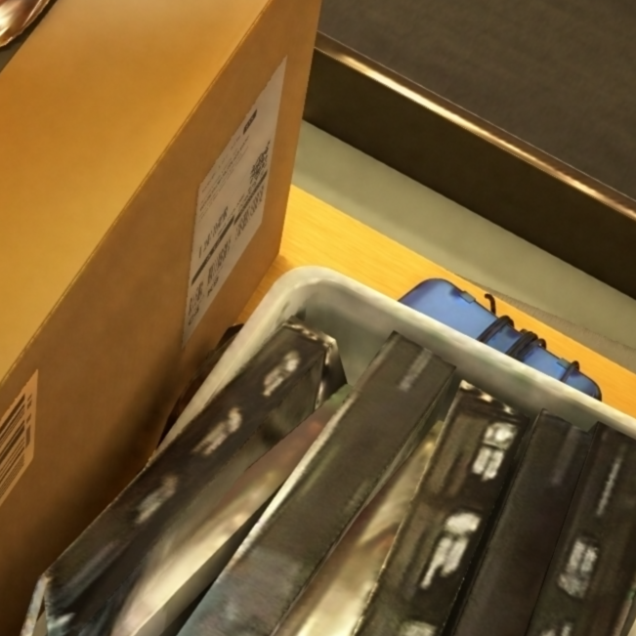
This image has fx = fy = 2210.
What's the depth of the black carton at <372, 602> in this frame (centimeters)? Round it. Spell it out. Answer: One hundred eight centimetres.
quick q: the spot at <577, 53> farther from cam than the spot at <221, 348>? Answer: Yes.
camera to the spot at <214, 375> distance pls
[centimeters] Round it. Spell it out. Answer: One hundred nineteen centimetres.
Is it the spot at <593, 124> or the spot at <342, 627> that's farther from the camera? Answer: The spot at <593, 124>.
